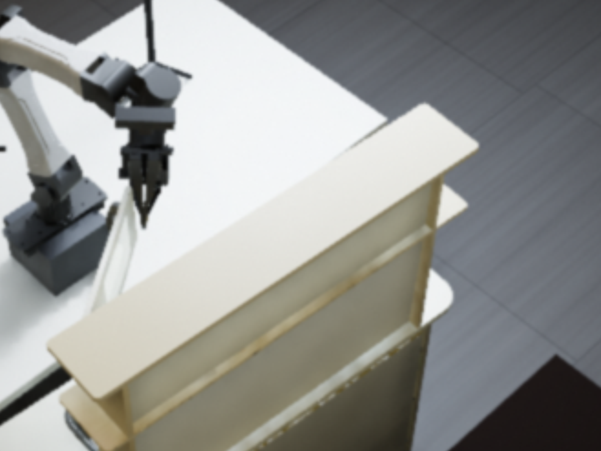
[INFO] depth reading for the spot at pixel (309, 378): 2.42 m.
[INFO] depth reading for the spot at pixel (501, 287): 3.32 m.
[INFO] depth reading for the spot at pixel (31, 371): 2.60 m.
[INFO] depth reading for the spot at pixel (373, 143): 2.27 m.
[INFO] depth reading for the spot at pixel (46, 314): 2.68 m.
